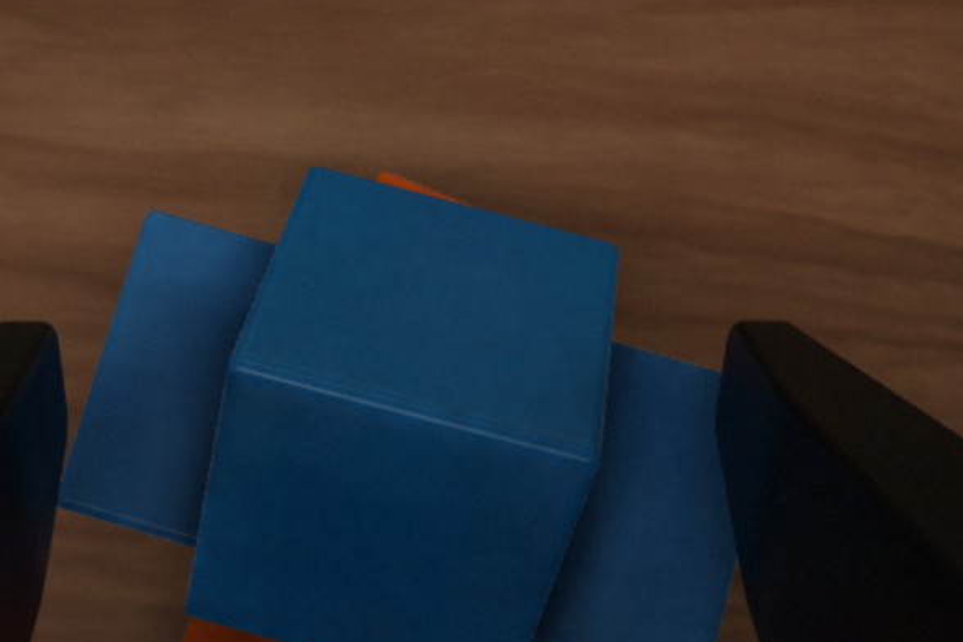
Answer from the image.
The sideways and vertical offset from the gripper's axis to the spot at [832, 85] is 6.1 cm right and 1.3 cm down.
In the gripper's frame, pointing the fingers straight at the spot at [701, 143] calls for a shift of 4.3 cm right and 1.9 cm down.
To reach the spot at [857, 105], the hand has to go right.
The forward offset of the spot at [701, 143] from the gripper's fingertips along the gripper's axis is 8.4 cm.
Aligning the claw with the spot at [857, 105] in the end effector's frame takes 6.4 cm right and 1.5 cm down.
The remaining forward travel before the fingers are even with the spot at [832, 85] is 8.9 cm.
